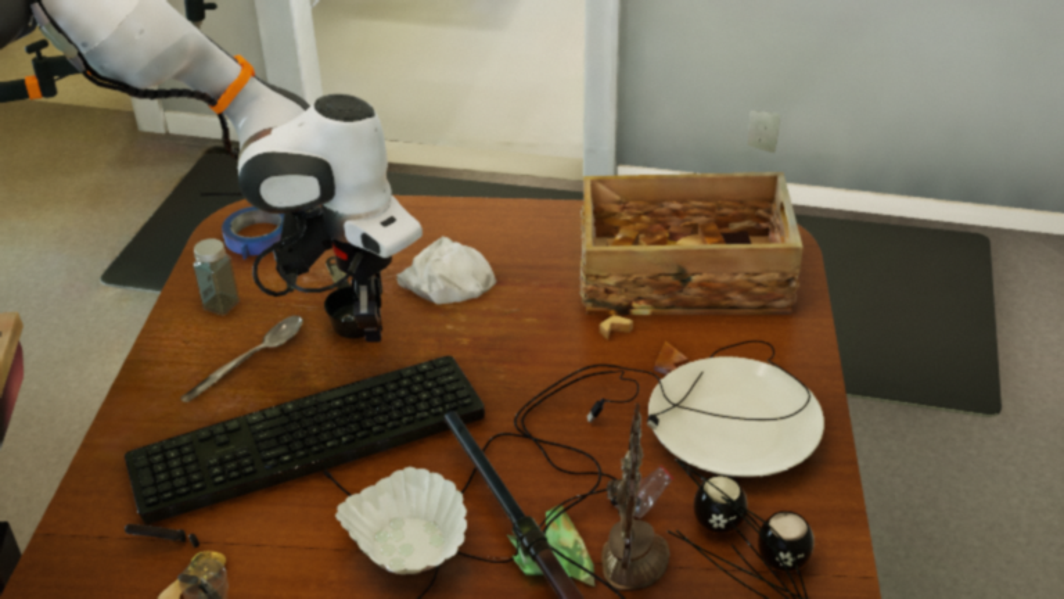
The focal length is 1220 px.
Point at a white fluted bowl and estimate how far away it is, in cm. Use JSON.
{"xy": [378, 504], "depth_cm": 147.9}
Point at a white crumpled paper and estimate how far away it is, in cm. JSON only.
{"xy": [463, 272], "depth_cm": 183.1}
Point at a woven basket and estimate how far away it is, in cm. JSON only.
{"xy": [700, 271], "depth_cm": 173.8}
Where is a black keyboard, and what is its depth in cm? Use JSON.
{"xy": [218, 473], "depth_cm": 152.5}
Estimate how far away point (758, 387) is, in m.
1.641
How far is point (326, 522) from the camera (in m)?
1.491
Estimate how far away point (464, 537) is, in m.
1.466
